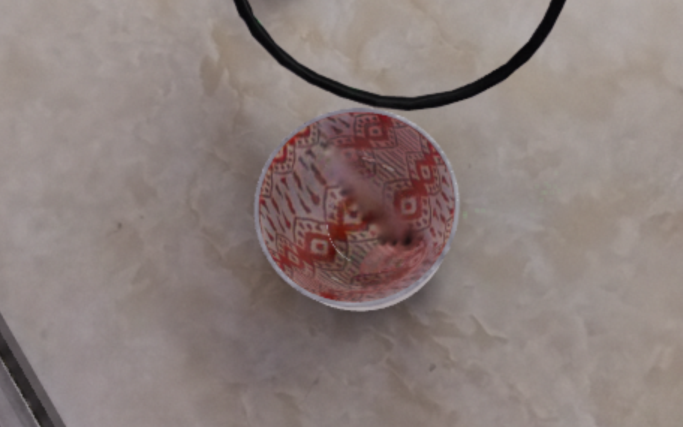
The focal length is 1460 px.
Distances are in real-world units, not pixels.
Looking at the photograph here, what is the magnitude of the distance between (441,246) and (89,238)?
244mm

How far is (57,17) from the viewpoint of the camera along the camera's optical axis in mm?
1001

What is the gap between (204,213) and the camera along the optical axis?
0.952 m

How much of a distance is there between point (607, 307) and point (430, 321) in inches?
4.34

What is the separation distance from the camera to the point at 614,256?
0.915m

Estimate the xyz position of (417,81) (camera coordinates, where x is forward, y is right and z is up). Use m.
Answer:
(0.960, 0.050, 0.087)

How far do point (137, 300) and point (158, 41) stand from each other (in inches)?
7.03

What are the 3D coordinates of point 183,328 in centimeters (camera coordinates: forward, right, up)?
(93.4, -10.1, -7.4)

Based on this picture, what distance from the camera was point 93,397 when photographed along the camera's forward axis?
928 mm

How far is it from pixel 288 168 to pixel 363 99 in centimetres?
20.9

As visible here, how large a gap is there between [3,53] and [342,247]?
27.8cm

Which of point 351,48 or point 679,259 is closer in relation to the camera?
point 679,259

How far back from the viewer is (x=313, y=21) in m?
0.979

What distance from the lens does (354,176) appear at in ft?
3.017

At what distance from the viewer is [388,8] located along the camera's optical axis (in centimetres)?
97.6

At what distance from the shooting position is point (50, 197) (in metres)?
0.967

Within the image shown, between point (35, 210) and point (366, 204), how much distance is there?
0.222 metres

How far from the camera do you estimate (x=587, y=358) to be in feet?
2.953

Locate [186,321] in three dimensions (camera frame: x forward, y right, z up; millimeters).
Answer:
(935, -99, -69)
